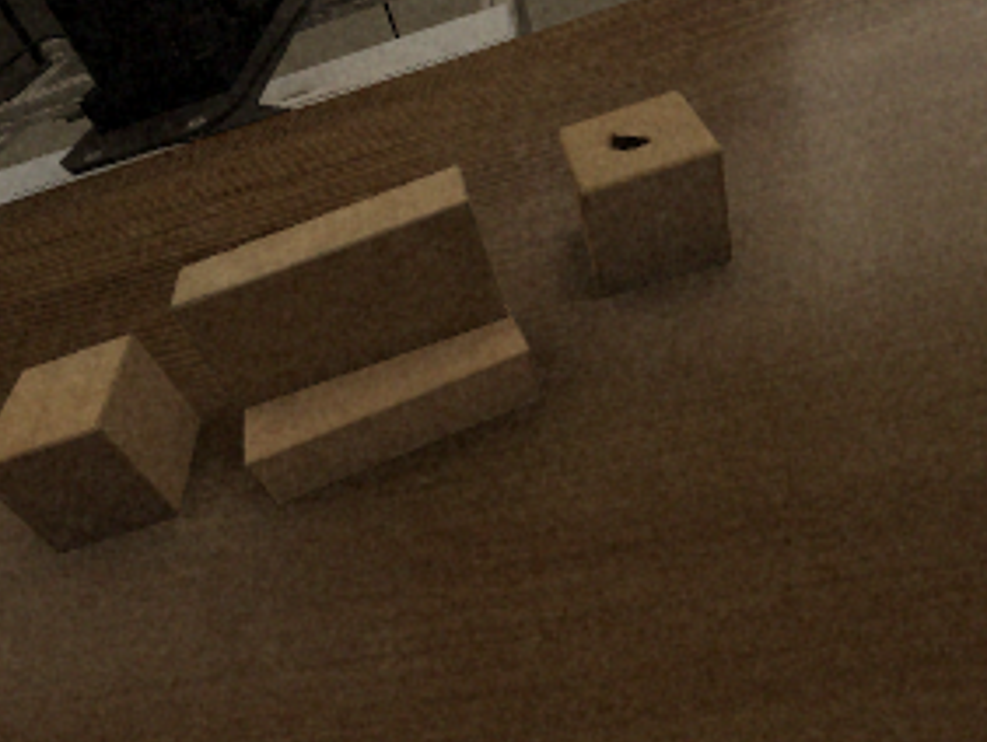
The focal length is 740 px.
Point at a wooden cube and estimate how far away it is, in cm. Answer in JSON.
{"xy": [89, 418], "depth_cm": 14.5}
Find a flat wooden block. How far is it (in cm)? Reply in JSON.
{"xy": [460, 390], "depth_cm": 14.5}
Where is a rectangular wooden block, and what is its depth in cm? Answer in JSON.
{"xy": [274, 327], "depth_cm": 14.4}
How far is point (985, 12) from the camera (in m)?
0.206
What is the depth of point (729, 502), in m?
0.121
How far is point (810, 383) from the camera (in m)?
0.133
